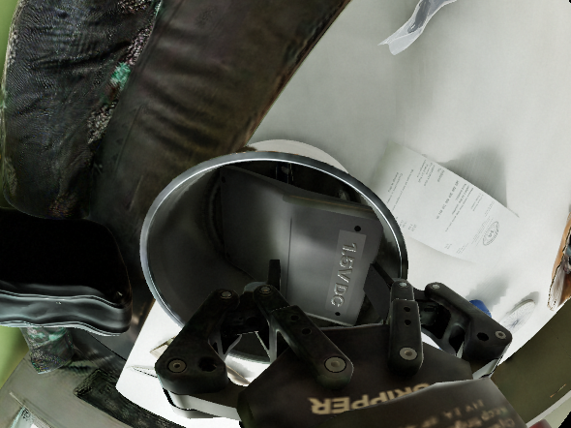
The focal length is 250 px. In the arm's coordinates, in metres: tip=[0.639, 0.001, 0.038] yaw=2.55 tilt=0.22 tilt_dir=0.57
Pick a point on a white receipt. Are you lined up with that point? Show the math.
White receipt: at (480, 237)
Spot straight below the gripper: (320, 261)
Gap right in the image ≈ 0.196 m
Gap up in the image ≈ -0.009 m (measured parallel to the ground, though from here the point appears above the landing spot)
Image right, in the arm's axes = (cos(yaw), sin(yaw)) = (cos(2.55), sin(2.55)) = (-0.830, 0.558)
Image up, in the arm's axes = (-sin(yaw), cos(yaw)) = (-0.558, -0.830)
Move = gap right * image right + gap up * image up = 0.196 * (-0.830, 0.558) + (-0.009) * (-0.558, -0.830) = (-0.158, 0.117) m
Target = tip + move = (0.639, 0.001) + (-0.158, 0.117) = (0.481, 0.118) m
Length of the move = sqrt((-0.158)^2 + 0.117^2) = 0.197 m
Lined up (within 0.02 m)? 0.197 >= 0.02, so no
